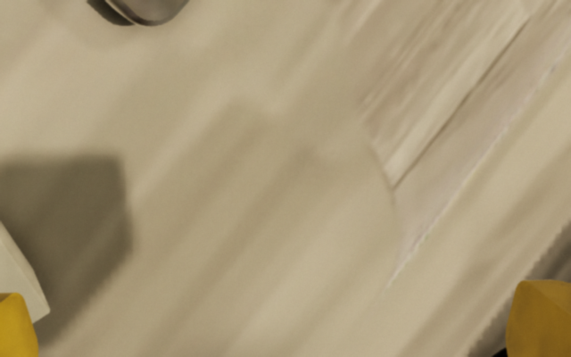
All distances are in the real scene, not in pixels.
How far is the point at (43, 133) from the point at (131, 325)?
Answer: 2.9 inches
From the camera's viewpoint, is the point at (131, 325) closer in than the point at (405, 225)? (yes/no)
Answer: yes
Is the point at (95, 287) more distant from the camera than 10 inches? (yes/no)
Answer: no
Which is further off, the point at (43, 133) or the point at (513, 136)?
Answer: the point at (513, 136)
